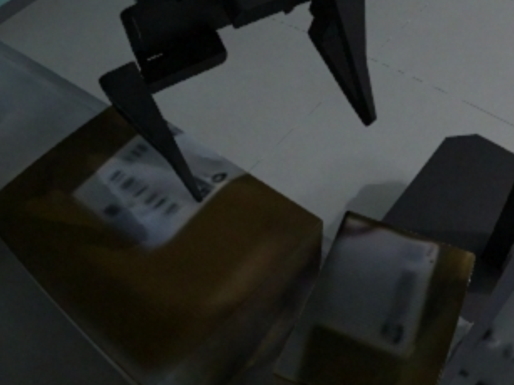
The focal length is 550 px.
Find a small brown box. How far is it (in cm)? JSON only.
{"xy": [357, 349], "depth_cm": 28.3}
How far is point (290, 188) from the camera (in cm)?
158.2
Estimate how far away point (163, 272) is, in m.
0.296
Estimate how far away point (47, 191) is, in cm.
33.6
